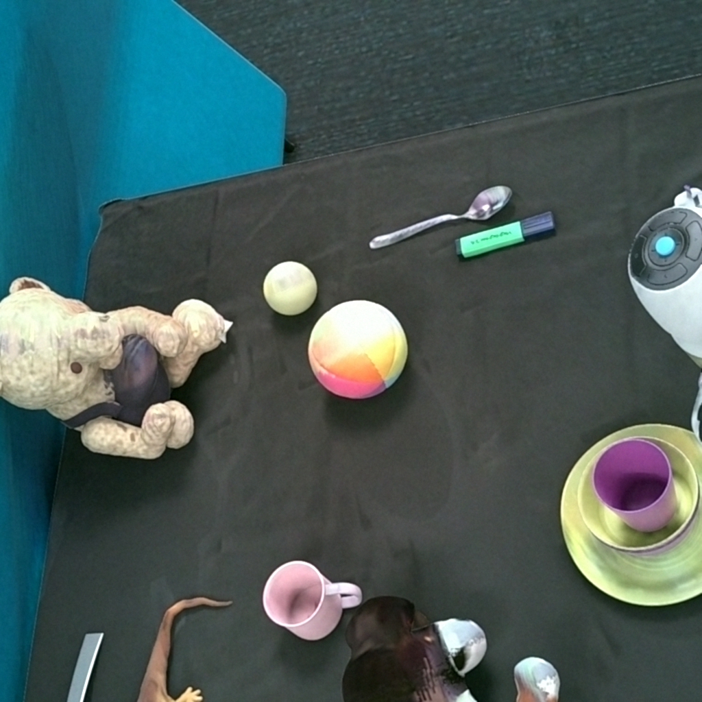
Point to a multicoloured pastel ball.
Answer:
(362, 333)

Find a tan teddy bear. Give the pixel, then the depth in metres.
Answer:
(53, 347), 1.516 metres

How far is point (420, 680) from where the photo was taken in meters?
1.318

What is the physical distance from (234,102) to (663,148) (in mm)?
946

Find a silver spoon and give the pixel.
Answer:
[491,196]

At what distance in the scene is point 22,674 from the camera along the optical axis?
1.639 meters

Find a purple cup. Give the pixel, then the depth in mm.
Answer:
(630, 466), 1373 mm

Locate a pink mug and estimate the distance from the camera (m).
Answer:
(305, 589), 1.507 m

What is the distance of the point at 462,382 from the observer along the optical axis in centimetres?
155.2

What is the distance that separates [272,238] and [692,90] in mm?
543

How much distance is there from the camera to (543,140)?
1658 mm

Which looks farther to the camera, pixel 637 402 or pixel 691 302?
pixel 637 402

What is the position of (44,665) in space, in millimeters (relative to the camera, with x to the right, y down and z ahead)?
(-356, 364, 1596)

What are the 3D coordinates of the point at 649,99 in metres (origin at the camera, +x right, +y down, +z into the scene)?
(0.353, -0.297, 1.626)

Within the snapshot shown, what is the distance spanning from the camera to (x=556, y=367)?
4.971ft

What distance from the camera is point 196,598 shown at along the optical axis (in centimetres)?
154.4

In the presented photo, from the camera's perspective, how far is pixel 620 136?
5.311ft

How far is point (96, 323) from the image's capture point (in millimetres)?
1529

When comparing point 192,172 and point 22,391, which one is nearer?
point 22,391

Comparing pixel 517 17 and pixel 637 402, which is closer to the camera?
pixel 637 402

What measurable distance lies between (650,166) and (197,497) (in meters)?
0.653

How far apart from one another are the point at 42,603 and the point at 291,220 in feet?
1.845

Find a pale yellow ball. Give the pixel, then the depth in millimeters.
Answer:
[288,295], 1633 millimeters
